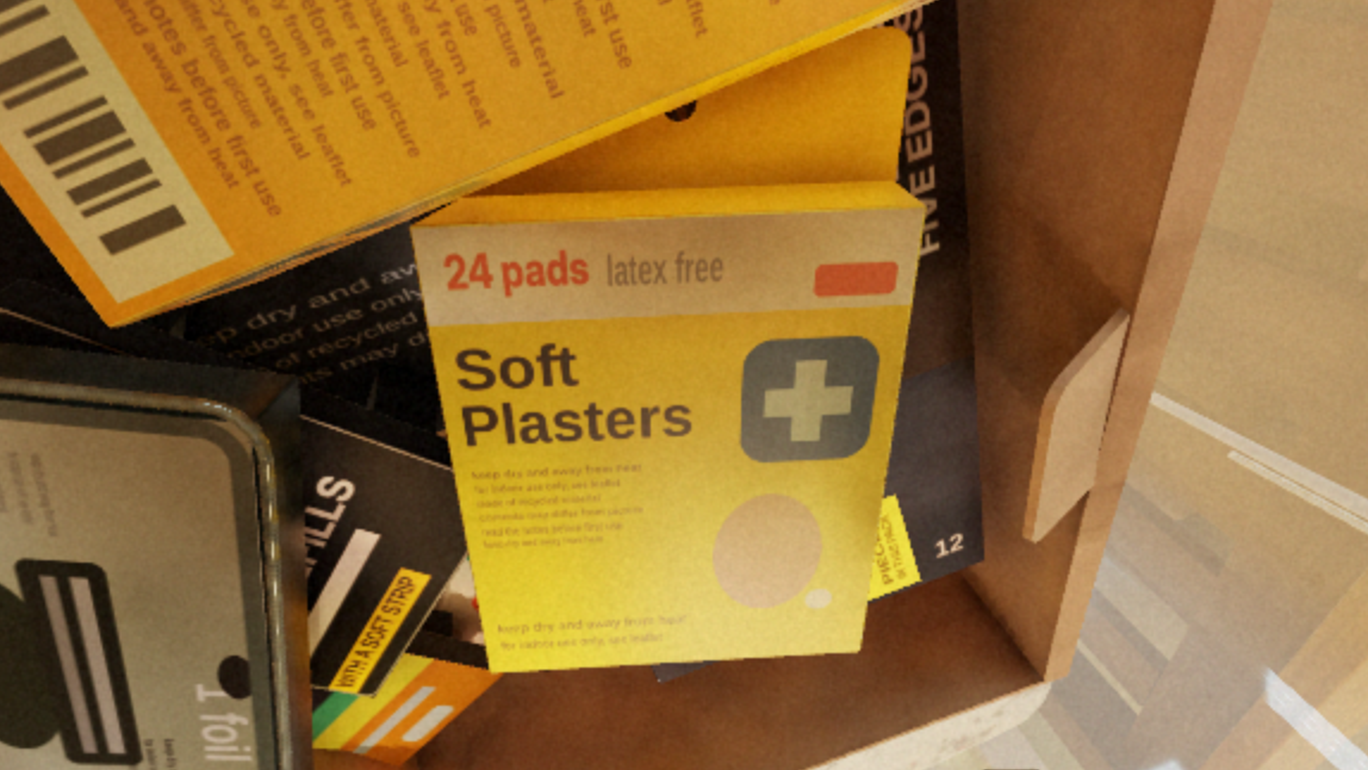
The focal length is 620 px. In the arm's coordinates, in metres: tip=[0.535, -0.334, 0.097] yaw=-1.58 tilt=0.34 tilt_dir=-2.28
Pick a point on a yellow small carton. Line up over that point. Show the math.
Yellow small carton: at (625, 282)
Going straight down, the gripper lands at: (648, 608)
Error right in the picture ~ 0.001 m
Error up in the picture ~ 0.064 m
Picture right, in the arm's axes = (cos(yaw), sin(yaw)) = (cos(-1.58), sin(-1.58)) = (-0.009, -1.000)
Picture up, in the arm's axes = (-sin(yaw), cos(yaw)) = (1.000, -0.009)
Move = error right * picture right + error up * picture up = 0.001 * (-0.009, -1.000) + 0.064 * (1.000, -0.009) = (0.064, -0.002) m
Goal = tip + move = (0.535, -0.334) + (0.064, -0.002) = (0.599, -0.336) m
Distance to move = sqrt(0.064**2 + (-0.002)**2) = 0.064 m
Lined up before the move (within 0.02 m)? 0.064 >= 0.02, so no
